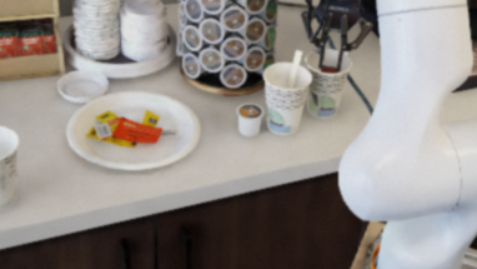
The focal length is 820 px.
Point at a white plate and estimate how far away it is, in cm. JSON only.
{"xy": [160, 106], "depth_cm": 153.0}
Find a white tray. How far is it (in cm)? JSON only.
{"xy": [140, 69], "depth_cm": 159.7}
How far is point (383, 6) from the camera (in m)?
0.97
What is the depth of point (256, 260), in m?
1.58
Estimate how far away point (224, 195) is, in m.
1.42
